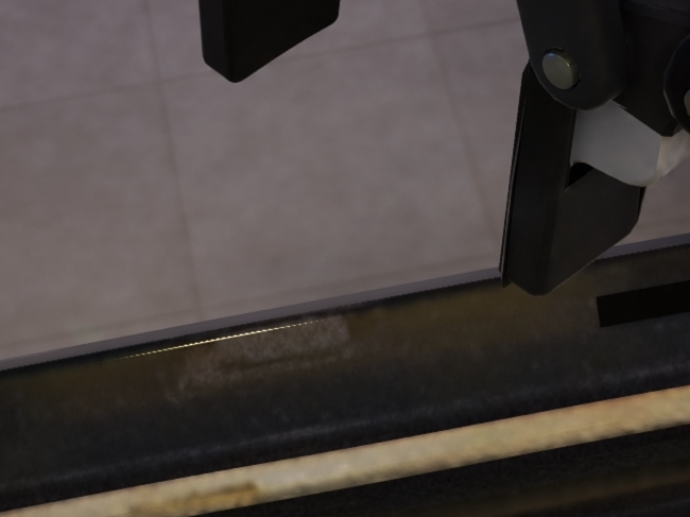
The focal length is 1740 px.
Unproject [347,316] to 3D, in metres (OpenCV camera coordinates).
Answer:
(0.001, 0.018, 0.547)

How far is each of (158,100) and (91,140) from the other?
65 millimetres

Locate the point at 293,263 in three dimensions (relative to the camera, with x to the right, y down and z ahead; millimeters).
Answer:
(-39, 4, 1308)

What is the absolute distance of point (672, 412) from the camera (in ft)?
1.778

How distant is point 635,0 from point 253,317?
382 millimetres

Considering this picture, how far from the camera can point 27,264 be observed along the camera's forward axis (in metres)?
1.318

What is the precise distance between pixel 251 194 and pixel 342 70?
0.470 ft

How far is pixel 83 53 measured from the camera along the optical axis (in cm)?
144.0

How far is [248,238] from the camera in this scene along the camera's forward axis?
4.341ft

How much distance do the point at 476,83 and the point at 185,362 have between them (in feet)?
2.916

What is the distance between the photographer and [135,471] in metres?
0.546

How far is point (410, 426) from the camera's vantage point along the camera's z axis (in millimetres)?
552

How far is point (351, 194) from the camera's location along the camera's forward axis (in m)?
1.342

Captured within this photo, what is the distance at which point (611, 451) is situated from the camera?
55.0 cm

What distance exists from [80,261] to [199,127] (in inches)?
6.00

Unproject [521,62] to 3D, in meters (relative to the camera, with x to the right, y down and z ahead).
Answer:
(0.144, -0.160, 1.413)

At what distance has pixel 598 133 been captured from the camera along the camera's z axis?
0.656 feet

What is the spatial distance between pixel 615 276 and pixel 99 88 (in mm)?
921
